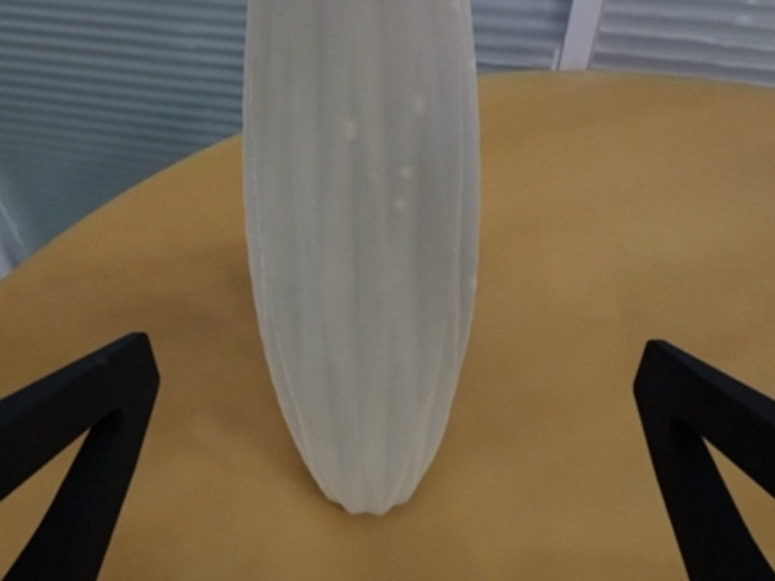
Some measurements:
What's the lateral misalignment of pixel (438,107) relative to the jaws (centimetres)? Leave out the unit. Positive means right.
+0.9

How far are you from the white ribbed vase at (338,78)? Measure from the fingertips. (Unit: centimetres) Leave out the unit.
5.9

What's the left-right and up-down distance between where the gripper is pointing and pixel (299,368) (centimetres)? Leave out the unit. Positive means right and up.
-3.0, -4.0

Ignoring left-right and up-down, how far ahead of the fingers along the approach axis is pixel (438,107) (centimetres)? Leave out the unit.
3.6

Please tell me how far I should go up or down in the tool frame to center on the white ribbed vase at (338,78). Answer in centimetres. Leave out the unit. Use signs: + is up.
+5.0

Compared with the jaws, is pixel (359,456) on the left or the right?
left

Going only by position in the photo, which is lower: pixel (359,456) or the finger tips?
Pixel (359,456)

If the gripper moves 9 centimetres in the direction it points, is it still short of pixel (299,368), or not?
No

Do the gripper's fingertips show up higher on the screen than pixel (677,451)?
Yes

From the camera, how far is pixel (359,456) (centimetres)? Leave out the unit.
18.5

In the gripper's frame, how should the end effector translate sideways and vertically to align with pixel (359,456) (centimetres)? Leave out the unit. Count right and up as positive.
-1.3, -8.1

